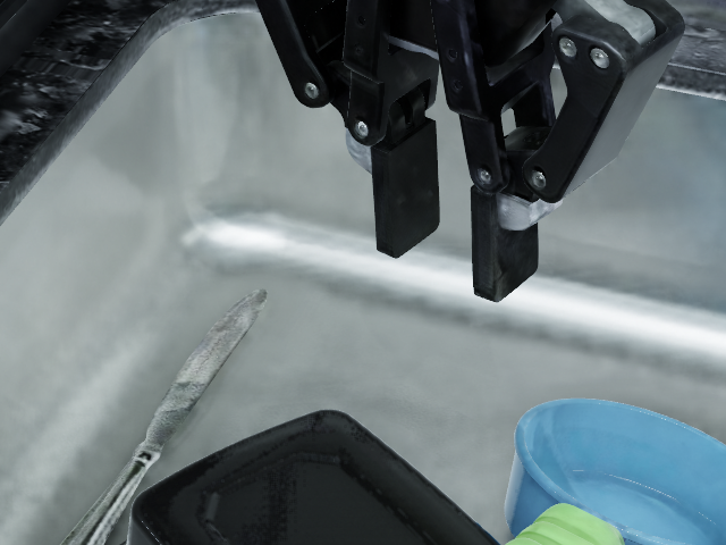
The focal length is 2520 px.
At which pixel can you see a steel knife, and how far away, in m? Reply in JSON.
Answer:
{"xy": [117, 494], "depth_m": 1.077}

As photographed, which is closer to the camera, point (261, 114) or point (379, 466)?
point (379, 466)

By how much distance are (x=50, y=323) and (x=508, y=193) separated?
44.9cm

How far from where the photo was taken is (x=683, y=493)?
1085 millimetres

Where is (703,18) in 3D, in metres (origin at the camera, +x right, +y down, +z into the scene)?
(0.147, -0.109, 1.089)

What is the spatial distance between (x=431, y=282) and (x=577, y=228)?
3.08 inches

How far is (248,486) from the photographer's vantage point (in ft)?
3.34

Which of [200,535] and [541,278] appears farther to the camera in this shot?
[541,278]

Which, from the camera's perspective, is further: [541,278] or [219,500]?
[541,278]

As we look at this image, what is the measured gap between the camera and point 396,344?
1158 millimetres

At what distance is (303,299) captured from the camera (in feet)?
3.89

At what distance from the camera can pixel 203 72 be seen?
1.15 metres

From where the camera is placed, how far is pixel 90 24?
1109mm

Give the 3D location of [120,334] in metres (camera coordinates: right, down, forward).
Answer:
(-0.111, 0.028, 1.150)

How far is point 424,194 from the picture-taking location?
729 millimetres

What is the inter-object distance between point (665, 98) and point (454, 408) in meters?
0.17

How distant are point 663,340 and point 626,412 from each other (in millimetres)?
71

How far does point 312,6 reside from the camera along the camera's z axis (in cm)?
70.9
